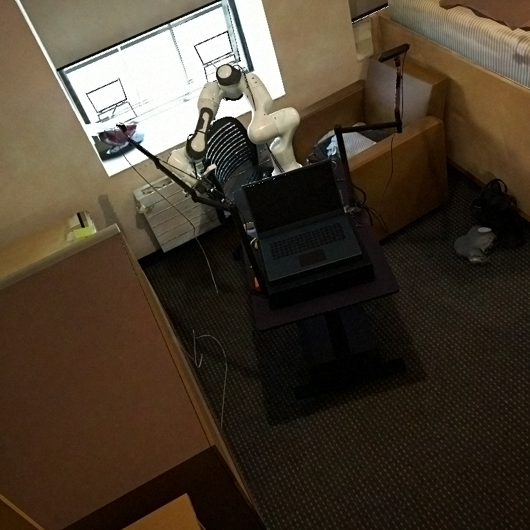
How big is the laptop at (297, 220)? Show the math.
True size: about 44.6 cm
Endpoints: (282, 173), (313, 271)
Size in the image = sqrt((313 - 282)^2 + (271 - 173)^2) = 103 px
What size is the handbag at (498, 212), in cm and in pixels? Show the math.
True size: about 38.8 cm
Endpoints: (481, 189), (522, 245)
Size in the image = sqrt((522 - 481)^2 + (245 - 189)^2) = 69 px
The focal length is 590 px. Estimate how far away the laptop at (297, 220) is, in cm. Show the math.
Distance from the camera = focal length * true size / size in the image = 590 * 44.6 / 103 = 255.5 cm
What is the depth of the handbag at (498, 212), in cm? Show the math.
Distance from the camera = focal length * true size / size in the image = 590 * 38.8 / 69 = 331.8 cm
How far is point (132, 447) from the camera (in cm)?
204.4
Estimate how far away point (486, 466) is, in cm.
244.8
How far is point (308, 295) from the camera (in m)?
2.422
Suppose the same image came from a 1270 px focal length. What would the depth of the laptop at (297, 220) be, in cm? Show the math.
Distance from the camera = focal length * true size / size in the image = 1270 * 44.6 / 103 = 549.9 cm
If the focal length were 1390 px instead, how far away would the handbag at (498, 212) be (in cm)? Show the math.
Distance from the camera = focal length * true size / size in the image = 1390 * 38.8 / 69 = 781.6 cm
